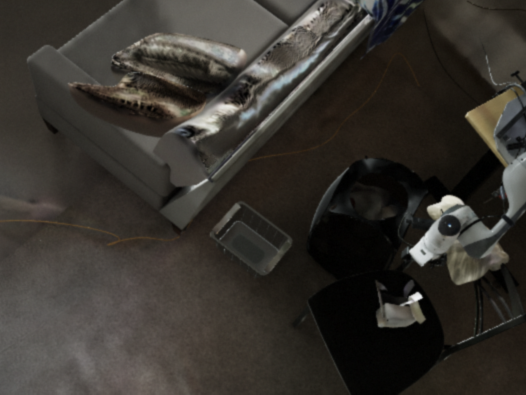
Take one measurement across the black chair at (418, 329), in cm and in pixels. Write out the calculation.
True size ≈ 40.7 cm
Opposite edges: (384, 270), (437, 363)
Size in pixels = √((437 - 384)² + (363 - 270)²) = 107 px
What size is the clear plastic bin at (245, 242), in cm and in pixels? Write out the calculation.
True size ≈ 31.2 cm
Opposite edges: (222, 218), (277, 261)
Size in pixels = √((277 - 222)² + (261 - 218)²) = 70 px
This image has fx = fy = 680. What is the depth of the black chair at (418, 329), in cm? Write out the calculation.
Depth = focal length × true size / size in pixels = 680 × 40.7 / 107 = 258.7 cm
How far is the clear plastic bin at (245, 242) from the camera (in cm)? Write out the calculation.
Depth = focal length × true size / size in pixels = 680 × 31.2 / 70 = 303.1 cm
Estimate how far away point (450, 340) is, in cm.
313.4
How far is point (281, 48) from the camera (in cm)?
269.7
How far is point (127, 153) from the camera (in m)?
2.737
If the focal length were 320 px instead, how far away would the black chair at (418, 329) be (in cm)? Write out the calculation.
Depth = focal length × true size / size in pixels = 320 × 40.7 / 107 = 121.7 cm
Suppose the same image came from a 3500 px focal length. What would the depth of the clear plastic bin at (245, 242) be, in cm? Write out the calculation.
Depth = focal length × true size / size in pixels = 3500 × 31.2 / 70 = 1560.0 cm
